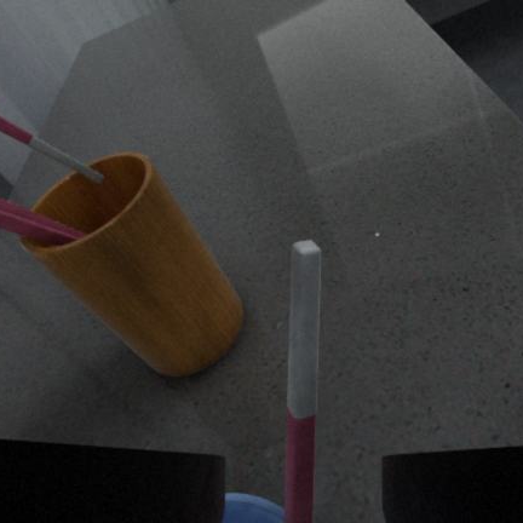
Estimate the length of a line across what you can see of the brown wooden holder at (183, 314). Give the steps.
Physical size ≈ 14.8 cm
Opposite edges: (62, 179), (229, 346)
Size in the image = √((229 − 62)² + (346 − 179)²) = 236 px
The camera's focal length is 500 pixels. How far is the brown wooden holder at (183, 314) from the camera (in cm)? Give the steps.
Depth = focal length × physical size / size in the image = 500 × 14.8 / 236 = 31.4 cm
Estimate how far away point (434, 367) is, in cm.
28.1
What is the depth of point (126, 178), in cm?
31.3
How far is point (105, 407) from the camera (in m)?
0.344
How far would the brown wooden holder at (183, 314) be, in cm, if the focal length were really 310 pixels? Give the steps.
Depth = focal length × physical size / size in the image = 310 × 14.8 / 236 = 19.4 cm
